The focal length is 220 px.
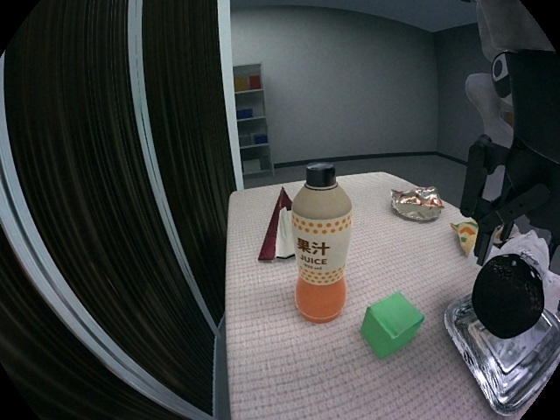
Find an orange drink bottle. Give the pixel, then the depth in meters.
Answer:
(329,230), 0.192 meters

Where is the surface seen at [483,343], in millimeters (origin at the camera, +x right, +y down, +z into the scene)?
(260, 170, 155)

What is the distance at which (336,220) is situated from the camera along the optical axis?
0.190m

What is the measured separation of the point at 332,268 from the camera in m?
0.214

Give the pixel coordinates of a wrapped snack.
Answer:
(430, 199)

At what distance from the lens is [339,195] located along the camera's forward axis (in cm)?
19.3

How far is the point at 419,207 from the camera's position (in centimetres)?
45.2

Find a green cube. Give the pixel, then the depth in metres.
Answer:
(389,323), 0.186 metres

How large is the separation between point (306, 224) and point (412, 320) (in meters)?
0.156

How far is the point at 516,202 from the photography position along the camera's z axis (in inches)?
2.99

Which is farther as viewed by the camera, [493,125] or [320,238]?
[493,125]

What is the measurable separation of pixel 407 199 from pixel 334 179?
36.4cm

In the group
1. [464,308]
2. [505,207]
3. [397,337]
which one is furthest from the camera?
[464,308]

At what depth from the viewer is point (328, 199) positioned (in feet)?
0.622

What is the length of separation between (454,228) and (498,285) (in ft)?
1.041

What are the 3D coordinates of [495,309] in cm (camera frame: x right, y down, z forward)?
(17.9, 8.3, 10.5)

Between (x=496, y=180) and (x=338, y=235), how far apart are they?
2.103ft

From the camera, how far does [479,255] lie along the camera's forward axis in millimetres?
122

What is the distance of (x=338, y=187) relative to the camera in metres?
0.198

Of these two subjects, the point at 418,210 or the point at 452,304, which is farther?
the point at 418,210
